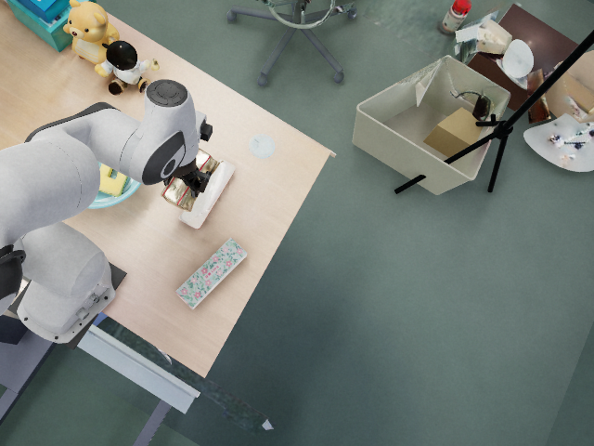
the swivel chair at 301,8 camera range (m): 2.16
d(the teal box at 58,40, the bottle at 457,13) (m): 1.64
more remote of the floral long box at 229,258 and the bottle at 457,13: bottle
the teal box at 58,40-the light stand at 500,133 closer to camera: teal box
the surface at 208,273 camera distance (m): 1.32
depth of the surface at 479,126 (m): 2.20
